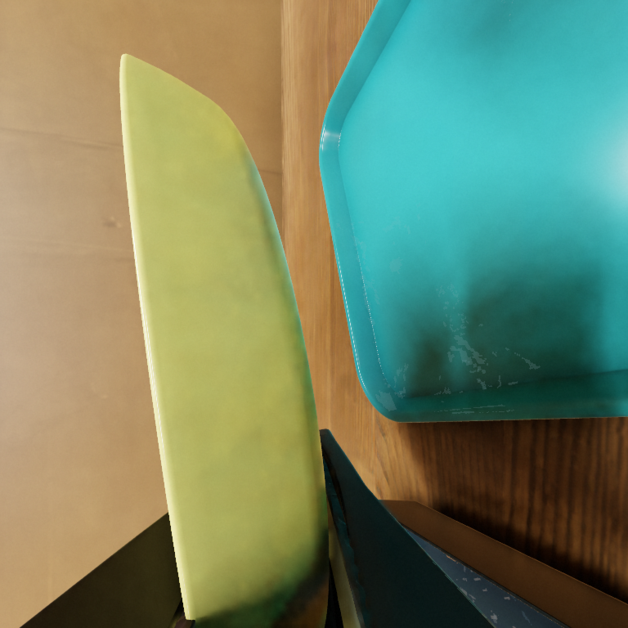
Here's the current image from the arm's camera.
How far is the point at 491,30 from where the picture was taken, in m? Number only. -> 0.177
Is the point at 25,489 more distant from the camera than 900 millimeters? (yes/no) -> No.
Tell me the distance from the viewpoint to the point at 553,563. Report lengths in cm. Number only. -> 15.7
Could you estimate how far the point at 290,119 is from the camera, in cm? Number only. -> 46.8
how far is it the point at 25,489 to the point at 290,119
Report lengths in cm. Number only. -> 58.7
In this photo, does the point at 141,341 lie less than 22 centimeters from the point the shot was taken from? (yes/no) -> No.
